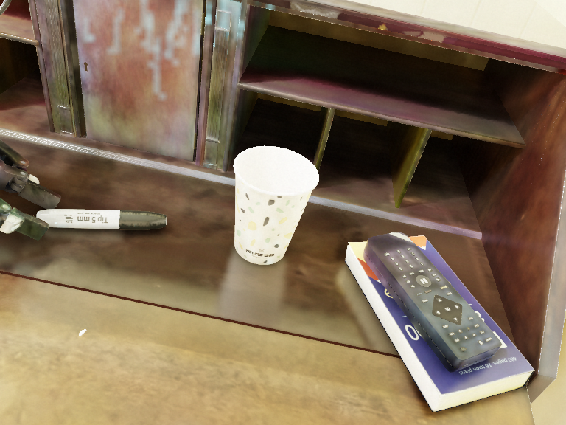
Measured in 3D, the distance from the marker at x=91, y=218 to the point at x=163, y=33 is 229 millimetres.
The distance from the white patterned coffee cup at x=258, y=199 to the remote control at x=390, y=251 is 154 millimetres.
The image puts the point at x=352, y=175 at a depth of 691 millimetres.
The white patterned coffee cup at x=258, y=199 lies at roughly 458 millimetres from the camera.
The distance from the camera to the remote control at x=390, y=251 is 496 millimetres.
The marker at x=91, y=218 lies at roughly 513 millimetres from the camera.
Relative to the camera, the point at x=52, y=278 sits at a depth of 461 millimetres.
